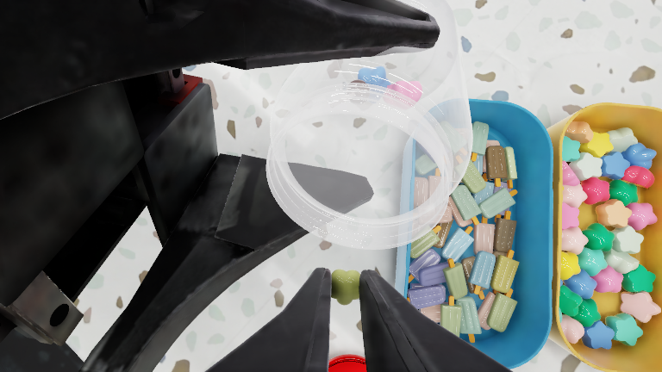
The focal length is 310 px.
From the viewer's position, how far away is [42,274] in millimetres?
75

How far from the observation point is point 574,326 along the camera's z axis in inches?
9.25

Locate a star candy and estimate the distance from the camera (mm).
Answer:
[590,315], 239 mm

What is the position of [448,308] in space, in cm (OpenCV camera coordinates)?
(9.2, 9.6, 24.4)

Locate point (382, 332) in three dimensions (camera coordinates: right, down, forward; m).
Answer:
(0.010, 0.029, 0.061)

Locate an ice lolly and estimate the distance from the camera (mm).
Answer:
(482, 273), 247 mm

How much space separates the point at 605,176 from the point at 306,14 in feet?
0.989

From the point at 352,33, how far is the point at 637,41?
1.154 ft

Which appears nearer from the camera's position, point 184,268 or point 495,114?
point 184,268

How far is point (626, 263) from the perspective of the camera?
0.240 metres

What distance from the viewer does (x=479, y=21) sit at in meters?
0.286

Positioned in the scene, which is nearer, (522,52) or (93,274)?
(93,274)

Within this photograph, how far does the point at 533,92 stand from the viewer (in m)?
0.277

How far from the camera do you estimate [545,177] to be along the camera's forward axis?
0.750 feet

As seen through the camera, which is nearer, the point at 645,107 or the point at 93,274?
the point at 93,274

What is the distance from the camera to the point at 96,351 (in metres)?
0.090

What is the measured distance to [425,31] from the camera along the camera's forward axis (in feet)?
0.299

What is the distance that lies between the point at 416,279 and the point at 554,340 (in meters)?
0.105

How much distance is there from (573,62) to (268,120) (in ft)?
0.912

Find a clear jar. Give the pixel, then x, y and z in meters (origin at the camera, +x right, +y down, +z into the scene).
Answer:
[399, 106], at (0.018, -0.021, 0.082)
